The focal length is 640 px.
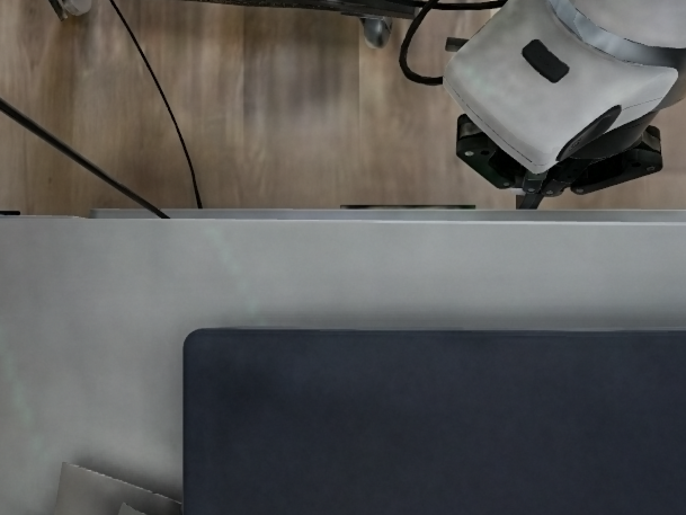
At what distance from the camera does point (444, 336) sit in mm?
192

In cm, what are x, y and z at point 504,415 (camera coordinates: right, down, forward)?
(4.7, 4.6, 18.6)

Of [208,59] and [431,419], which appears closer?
[431,419]

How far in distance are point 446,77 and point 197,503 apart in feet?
0.660

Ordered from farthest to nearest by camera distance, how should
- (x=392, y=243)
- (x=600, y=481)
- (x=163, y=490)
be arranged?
(x=163, y=490)
(x=392, y=243)
(x=600, y=481)

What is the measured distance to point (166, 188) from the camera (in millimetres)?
983

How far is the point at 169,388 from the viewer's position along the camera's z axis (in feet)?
0.876

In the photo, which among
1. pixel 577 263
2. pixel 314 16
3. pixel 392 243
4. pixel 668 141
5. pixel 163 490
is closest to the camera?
pixel 577 263

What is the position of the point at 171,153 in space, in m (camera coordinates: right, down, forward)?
(-0.264, -0.160, 0.983)

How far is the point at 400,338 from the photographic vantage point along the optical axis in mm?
196

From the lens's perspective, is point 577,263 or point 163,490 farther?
point 163,490

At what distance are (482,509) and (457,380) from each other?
1.48 inches

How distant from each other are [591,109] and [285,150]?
69.6 cm

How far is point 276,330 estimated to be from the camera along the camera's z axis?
209 millimetres

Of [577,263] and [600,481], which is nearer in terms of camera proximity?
[600,481]

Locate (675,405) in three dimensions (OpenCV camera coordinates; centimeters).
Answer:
(9.0, 4.0, 17.3)

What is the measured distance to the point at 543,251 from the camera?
22.5 centimetres

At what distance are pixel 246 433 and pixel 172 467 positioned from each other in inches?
2.95

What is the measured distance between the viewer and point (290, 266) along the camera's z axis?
0.254 meters

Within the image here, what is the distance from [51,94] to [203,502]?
3.350 feet

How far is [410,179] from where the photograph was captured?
0.865 metres

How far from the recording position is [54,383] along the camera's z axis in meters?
0.285

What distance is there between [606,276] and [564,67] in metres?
0.097
